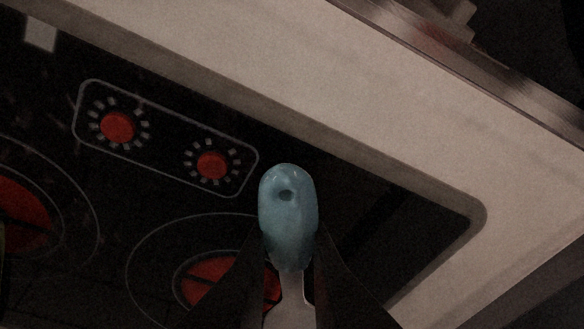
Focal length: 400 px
Question: hey which is further back, the slotted spatula at 286,221 or pixel 177,260
Reply in plain English.
Answer: The more distant is pixel 177,260.

Question: Camera distance of pixel 141,269, in cm? Round it. Reply in plain English.
Answer: I'd say 20 centimeters.

Question: Does the camera see pixel 268,282 from a shorter distance than pixel 14,119? Yes or no?
Answer: no

Question: distance camera pixel 301,290
Report lengths in cm. Round it. Reply in plain English.
Answer: Close to 16 centimeters.

Question: From the camera, how far is pixel 201,212, in cm? Round it. Reply in plain English.
Answer: I'd say 17 centimeters.

Question: Does pixel 59,209 fall at a range of less than 40 centimeters from the camera? Yes or no?
Answer: yes

